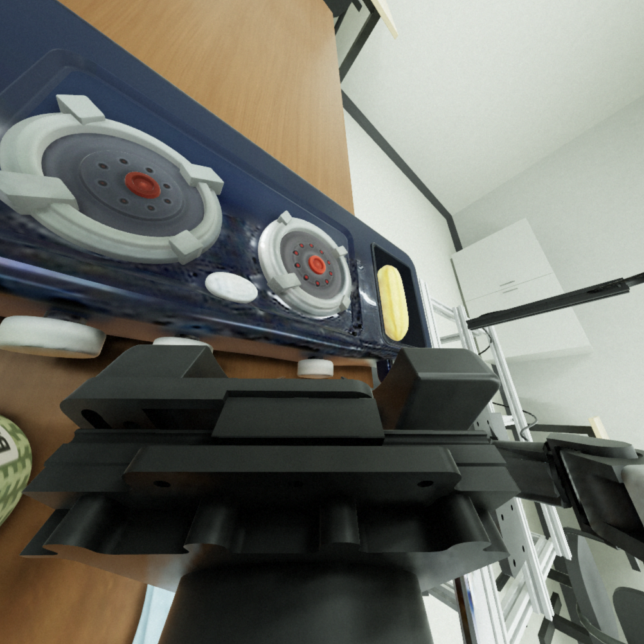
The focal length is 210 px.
est. distance the point at (631, 544) to the point at (61, 397) (metres):
0.40
the point at (83, 589) depth (metres):
0.09
the point at (268, 74) distance from lens (metres):
0.29
est. distance the point at (67, 379) to the point at (83, 589) (metres):
0.09
Distance (the point at (432, 610), the point at (338, 361)) (metres):
1.74
depth at the point at (432, 610) (metres):
1.07
the point at (631, 544) camera distance (metres):
0.17
